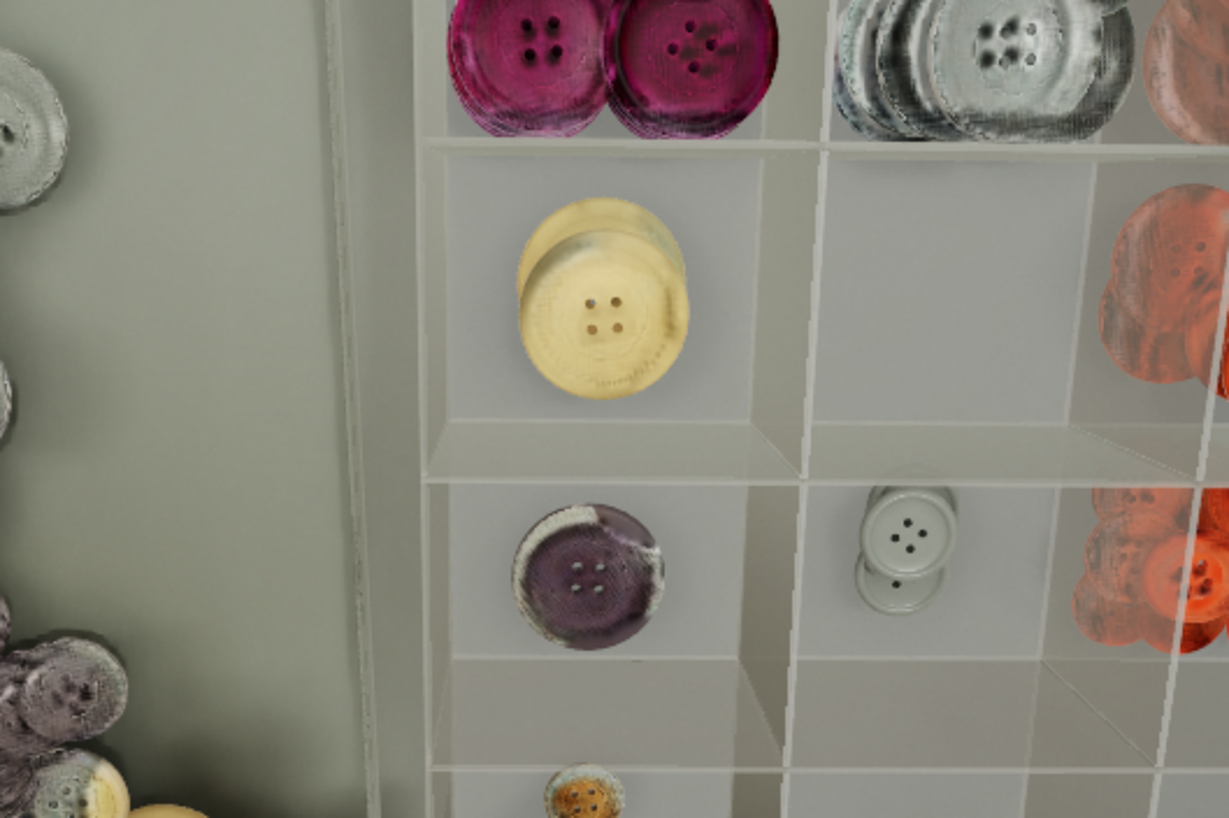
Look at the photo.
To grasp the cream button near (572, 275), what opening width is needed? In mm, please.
29 mm
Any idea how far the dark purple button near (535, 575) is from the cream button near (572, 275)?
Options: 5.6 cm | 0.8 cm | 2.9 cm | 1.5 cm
5.6 cm
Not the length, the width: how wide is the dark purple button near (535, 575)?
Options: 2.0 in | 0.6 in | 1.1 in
1.1 in
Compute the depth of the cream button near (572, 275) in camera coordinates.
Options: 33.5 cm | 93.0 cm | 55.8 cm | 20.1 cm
20.1 cm
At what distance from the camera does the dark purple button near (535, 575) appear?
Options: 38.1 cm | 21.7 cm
21.7 cm
